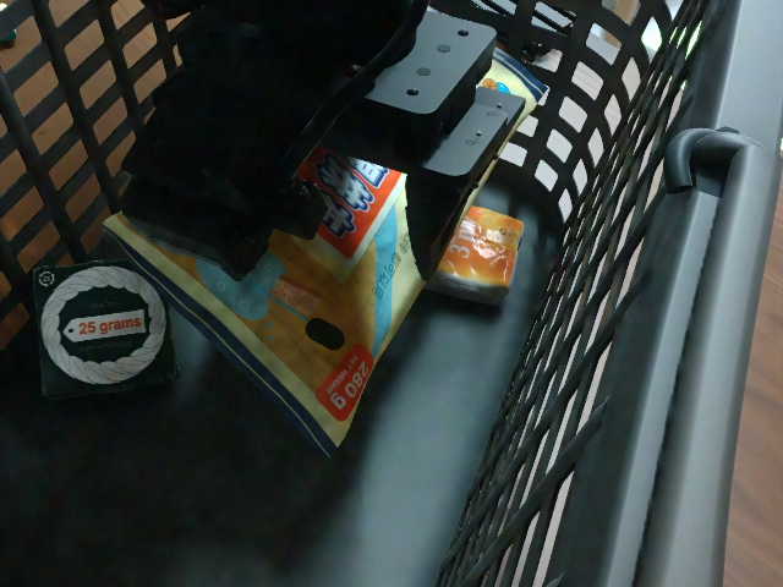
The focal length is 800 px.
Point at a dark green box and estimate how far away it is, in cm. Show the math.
Location: (124, 349)
Opposite edges: (37, 334), (171, 320)
Span in pixels = √((171 − 37)² + (334 − 320)²) = 135 px
True span ≈ 6.1 cm
Depth = focal length × true span ÷ span in pixels = 800 × 6.1 ÷ 135 = 36.1 cm
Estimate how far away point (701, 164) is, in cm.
17.2
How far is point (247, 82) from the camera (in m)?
0.26
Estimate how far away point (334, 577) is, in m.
0.36
